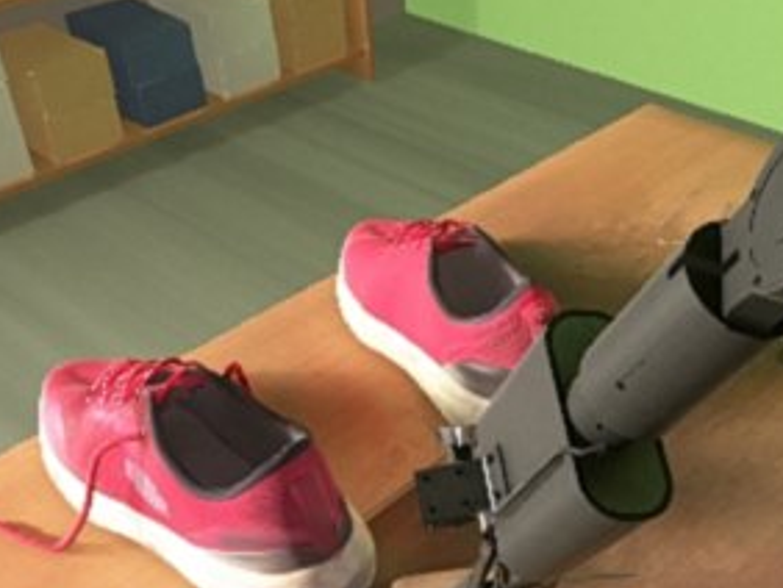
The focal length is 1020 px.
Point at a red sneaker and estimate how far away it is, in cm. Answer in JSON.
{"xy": [229, 550], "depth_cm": 58.8}
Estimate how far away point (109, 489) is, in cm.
64.7
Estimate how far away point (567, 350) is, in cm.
43.3
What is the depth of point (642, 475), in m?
0.418
